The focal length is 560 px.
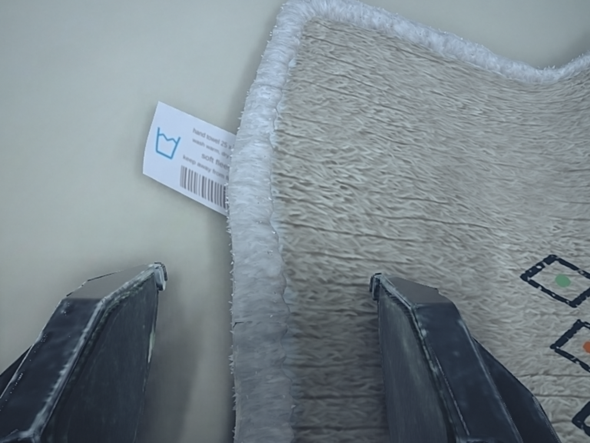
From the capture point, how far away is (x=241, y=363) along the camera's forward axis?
103 millimetres

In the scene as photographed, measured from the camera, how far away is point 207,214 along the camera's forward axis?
131 millimetres

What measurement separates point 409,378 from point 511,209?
6.6 cm

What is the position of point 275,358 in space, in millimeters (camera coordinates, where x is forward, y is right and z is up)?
(105, -4, -26)

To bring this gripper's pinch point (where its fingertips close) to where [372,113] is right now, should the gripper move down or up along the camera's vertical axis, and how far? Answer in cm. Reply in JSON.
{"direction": "up", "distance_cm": 3.9}

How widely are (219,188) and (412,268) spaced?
4.8 centimetres

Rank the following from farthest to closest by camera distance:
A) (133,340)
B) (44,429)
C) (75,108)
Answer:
1. (75,108)
2. (133,340)
3. (44,429)

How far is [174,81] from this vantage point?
15.4 centimetres

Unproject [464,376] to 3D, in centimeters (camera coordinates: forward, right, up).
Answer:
(6.7, 2.0, -1.8)

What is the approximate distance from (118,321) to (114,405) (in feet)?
0.04

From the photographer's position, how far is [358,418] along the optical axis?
10.1 cm

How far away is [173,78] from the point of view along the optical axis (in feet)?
0.51

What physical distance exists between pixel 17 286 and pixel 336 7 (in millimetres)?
117

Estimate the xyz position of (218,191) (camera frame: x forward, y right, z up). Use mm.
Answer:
(132, -18, 7)

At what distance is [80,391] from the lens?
0.228ft

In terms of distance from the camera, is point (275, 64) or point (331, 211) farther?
point (275, 64)

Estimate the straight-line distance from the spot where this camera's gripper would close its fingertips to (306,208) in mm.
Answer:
22

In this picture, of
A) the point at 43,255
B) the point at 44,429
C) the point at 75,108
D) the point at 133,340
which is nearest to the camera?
the point at 44,429

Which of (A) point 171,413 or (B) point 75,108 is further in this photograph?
(B) point 75,108

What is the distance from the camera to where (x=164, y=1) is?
0.17m

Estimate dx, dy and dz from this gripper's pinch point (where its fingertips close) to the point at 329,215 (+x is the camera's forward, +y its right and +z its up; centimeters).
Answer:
(1.4, 1.3, 1.3)

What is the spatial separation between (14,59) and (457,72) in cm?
12.2

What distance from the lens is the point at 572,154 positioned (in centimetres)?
14.0

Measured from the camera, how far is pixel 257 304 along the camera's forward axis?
0.360 feet

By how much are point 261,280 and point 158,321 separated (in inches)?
0.90

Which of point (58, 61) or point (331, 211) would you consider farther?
point (58, 61)

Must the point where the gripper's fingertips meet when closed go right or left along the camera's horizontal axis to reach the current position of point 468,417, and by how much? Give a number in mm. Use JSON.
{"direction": "right", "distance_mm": 24}
